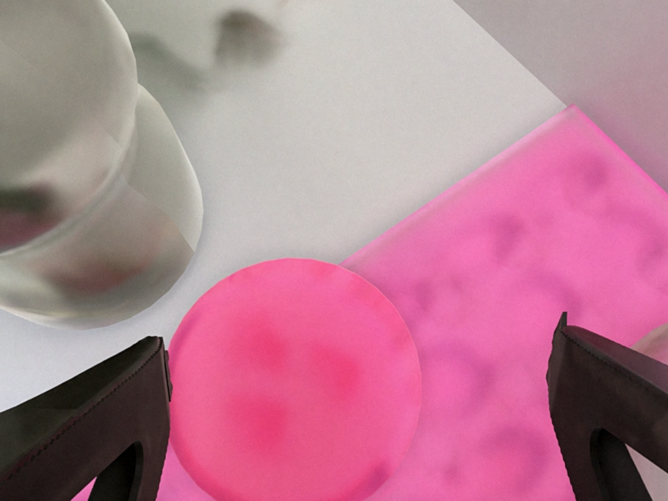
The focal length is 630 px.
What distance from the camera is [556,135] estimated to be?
15.7 cm

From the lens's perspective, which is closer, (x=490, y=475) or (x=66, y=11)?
(x=66, y=11)

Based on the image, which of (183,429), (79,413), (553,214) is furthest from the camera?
(553,214)

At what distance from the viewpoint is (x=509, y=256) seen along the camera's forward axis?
152mm

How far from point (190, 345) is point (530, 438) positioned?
7.5 centimetres

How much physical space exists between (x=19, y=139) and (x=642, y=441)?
88 mm

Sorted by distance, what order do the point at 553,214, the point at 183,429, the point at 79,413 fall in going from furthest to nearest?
the point at 553,214
the point at 183,429
the point at 79,413

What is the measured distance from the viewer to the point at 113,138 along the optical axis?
0.316 ft

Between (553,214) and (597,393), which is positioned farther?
(553,214)

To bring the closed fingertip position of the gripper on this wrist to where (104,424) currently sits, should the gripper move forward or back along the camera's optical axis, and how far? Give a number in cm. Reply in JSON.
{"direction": "back", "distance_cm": 3.2}

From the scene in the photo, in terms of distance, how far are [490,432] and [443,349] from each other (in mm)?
20

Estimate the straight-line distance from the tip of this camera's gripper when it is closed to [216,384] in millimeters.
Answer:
37

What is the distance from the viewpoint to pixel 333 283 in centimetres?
13.7

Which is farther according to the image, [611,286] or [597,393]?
[611,286]

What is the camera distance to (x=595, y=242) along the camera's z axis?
0.149 meters

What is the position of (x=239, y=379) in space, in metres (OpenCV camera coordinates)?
(-0.020, 0.027, 0.131)

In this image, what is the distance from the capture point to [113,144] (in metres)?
0.097

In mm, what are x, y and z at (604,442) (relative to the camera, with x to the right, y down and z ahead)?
(42, 30, 97)

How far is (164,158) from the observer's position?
0.126m

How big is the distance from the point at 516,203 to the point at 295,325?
6.1 centimetres

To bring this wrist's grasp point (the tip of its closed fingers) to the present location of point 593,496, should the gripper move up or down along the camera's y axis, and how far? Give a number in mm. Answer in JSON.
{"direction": "down", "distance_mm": 17}

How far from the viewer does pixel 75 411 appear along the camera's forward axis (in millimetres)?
71

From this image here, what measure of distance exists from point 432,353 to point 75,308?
7.6 centimetres

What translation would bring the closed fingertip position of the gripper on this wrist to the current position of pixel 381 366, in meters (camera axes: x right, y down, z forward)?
(0.005, 0.005, 0.022)

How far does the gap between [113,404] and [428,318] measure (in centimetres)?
8.3

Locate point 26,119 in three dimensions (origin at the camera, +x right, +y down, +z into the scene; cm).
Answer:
(-4.0, -1.7, 8.2)

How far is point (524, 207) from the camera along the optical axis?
0.497ft
